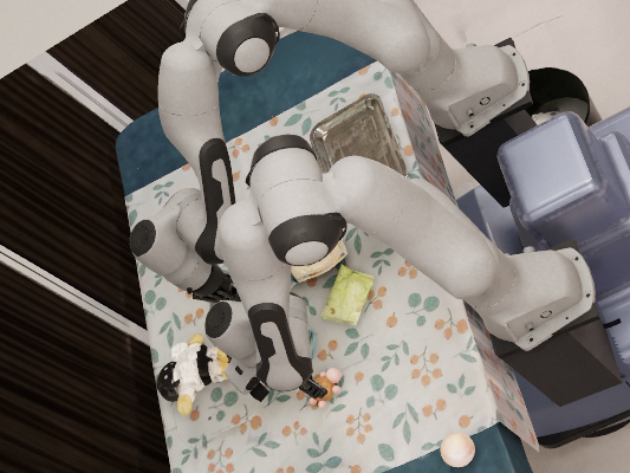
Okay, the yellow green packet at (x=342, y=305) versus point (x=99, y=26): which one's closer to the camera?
The yellow green packet at (x=342, y=305)
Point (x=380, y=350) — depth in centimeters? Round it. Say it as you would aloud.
Two hundred eighty-one centimetres
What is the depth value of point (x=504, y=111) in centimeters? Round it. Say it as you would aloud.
Two hundred eighty-seven centimetres
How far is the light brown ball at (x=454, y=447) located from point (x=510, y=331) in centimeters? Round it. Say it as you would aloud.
Twenty-three centimetres
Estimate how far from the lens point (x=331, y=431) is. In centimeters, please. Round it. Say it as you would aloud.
Two hundred eighty centimetres
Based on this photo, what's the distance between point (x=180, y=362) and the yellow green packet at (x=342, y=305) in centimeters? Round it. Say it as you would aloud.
Thirty-seven centimetres
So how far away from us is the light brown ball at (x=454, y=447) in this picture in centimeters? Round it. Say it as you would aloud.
Two hundred fifty-seven centimetres
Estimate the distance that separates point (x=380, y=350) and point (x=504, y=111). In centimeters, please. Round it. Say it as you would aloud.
Fifty-four centimetres
